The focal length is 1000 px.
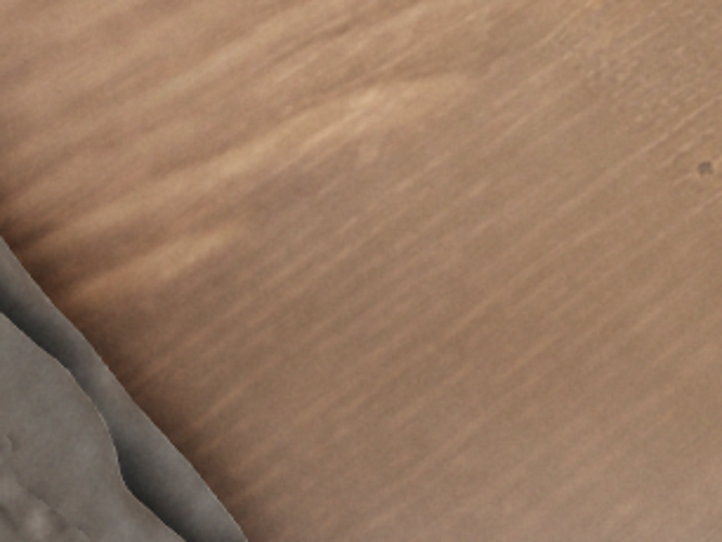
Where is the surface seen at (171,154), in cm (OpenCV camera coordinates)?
(-3.9, -2.4, 20.4)

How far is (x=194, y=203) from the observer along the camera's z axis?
0.668 ft

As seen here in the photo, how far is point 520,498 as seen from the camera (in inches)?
8.14

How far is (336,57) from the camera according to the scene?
0.217 meters

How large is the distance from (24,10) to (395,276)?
0.310 feet

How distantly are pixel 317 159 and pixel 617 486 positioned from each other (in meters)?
0.093

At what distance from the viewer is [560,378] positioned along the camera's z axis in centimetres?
21.4

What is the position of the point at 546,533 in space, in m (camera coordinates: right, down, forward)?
(0.038, 0.054, 0.207)

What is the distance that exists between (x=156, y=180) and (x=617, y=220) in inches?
3.96

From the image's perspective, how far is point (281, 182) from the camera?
20.9 centimetres

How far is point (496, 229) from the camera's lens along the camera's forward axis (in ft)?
0.714

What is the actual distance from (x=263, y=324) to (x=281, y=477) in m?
0.031

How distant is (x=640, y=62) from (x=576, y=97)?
0.061ft

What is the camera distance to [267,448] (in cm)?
19.7

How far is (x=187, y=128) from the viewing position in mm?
206

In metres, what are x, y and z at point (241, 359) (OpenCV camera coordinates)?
(-0.024, 0.018, 0.199)

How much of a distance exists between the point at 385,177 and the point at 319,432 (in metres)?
0.056

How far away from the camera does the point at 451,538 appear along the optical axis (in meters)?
0.202
